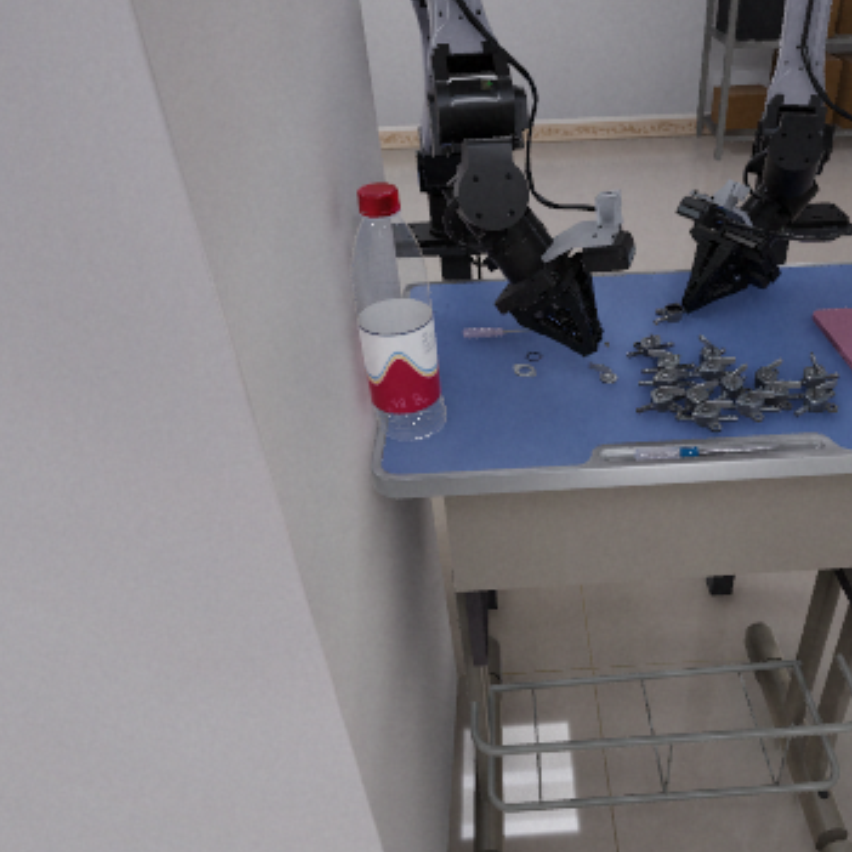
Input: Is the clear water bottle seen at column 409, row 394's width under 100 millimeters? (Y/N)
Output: Y
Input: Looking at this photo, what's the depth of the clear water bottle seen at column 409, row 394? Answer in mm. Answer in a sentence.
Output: I'd estimate 671 millimeters.
